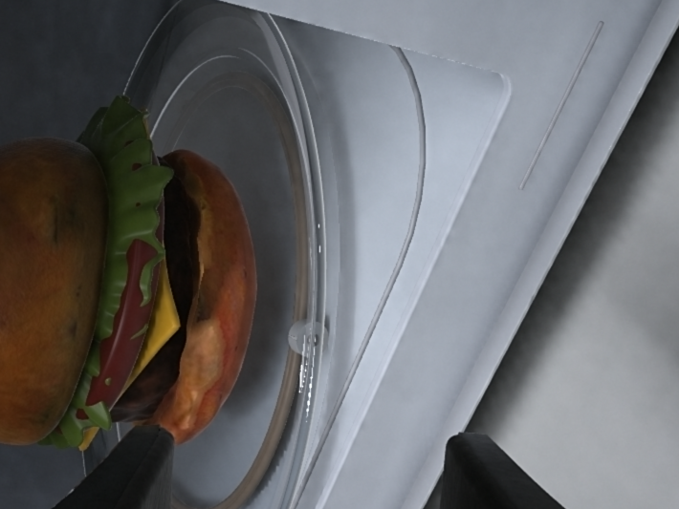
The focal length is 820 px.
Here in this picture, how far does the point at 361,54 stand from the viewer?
0.233 metres

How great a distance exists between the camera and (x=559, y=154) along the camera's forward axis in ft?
0.629

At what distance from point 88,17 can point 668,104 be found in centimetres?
27.5

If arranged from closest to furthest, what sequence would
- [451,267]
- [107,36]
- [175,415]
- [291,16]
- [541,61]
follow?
[291,16] < [541,61] < [451,267] < [175,415] < [107,36]

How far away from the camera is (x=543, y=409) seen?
228 mm

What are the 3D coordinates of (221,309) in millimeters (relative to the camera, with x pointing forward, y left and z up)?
(245, 36, -17)

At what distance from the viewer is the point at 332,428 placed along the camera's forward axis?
0.226m

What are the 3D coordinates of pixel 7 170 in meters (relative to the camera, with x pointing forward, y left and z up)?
(0.241, 0.100, 0.025)

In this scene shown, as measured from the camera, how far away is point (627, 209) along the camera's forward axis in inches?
8.29

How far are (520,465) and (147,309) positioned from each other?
0.376 feet

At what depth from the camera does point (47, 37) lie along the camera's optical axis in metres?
0.376

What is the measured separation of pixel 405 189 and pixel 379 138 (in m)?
0.020

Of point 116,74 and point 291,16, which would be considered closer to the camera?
point 291,16

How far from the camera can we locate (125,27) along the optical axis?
38.8 cm

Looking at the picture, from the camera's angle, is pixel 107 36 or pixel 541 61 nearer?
pixel 541 61

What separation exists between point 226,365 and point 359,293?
56 mm

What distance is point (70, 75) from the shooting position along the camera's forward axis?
15.33 inches
